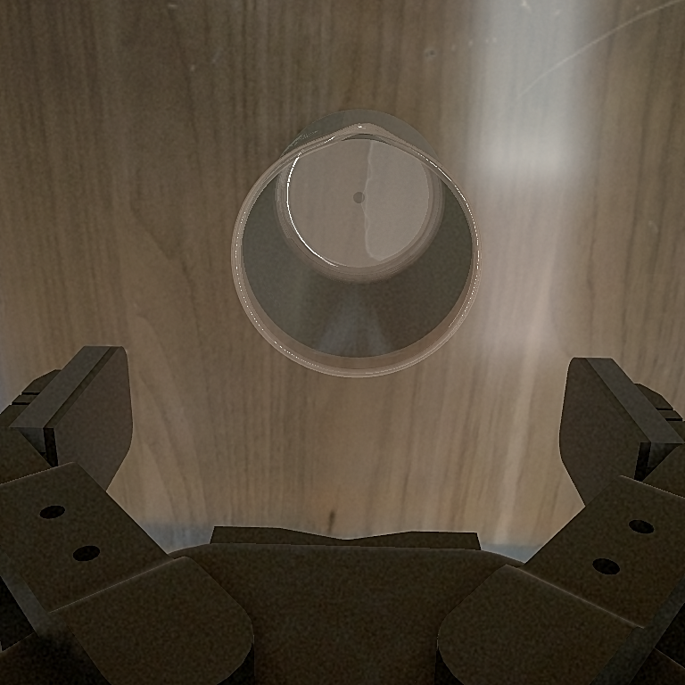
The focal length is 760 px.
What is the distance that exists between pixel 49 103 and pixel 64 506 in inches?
10.06

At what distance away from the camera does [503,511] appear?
14.16 inches

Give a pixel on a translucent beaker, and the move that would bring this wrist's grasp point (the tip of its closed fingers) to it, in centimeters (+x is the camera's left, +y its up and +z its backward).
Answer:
(364, 267), offset (-0.8, 4.0, -16.0)

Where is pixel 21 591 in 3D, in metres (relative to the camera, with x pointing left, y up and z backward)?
(0.030, -0.023, -0.071)

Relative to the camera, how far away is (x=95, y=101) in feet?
0.965

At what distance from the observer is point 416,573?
0.081 m

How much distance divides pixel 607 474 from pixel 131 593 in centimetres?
8.5

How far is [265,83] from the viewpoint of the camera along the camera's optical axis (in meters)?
0.290

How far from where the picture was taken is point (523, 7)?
0.277 metres

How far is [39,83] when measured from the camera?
292 mm

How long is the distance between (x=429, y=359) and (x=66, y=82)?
18.4 centimetres

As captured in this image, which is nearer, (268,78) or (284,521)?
(268,78)

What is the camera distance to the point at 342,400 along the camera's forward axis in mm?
340

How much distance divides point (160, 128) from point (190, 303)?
7.3 cm

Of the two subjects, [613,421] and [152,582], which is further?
[613,421]

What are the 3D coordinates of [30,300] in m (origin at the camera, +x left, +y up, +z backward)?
(0.134, 0.018, -0.326)

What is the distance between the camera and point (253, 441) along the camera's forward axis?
349 millimetres

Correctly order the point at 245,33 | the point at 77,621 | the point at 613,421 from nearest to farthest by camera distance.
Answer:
the point at 77,621, the point at 613,421, the point at 245,33
